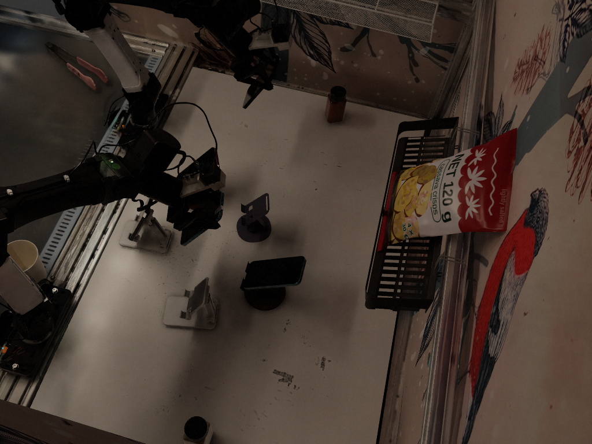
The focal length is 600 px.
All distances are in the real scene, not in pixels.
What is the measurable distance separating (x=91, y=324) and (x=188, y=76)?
0.78 metres

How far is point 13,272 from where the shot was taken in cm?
105.0

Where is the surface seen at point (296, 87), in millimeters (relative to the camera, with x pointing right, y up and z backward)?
(1, 401, -1797)

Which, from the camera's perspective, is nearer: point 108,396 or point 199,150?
point 108,396

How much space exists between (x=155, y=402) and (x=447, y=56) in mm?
1110

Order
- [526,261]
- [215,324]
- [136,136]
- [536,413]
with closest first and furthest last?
[536,413]
[526,261]
[215,324]
[136,136]

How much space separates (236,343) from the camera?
131.7 cm

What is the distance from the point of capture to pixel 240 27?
1.22 m

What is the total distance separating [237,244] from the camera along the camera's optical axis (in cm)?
144.6

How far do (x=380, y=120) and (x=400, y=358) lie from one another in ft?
2.23

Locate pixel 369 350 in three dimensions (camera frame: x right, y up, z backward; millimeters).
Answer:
(163, -283, -1329)

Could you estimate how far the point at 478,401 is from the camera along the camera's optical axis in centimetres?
78.9

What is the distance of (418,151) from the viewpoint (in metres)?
1.20

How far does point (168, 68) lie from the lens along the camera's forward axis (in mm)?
1736

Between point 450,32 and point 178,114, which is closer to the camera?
point 450,32

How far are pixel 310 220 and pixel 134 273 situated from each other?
17.30 inches

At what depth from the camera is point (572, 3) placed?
0.85 m
